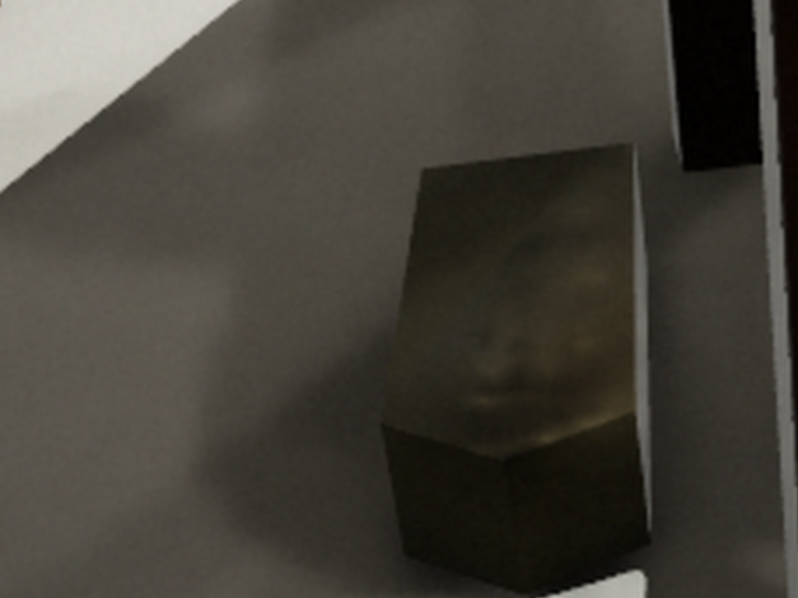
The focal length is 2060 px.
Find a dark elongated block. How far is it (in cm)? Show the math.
Location: (502, 281)
Opposite edges: (388, 372), (647, 367)
Span in pixels = √((647 - 388)² + (372 - 367)²) = 259 px
Real span ≈ 9.3 cm
Depth = focal length · real span / span in pixels = 2060 · 9.3 / 259 = 74.0 cm
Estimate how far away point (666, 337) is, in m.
0.84
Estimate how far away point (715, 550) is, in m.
0.73
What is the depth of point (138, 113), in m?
1.04
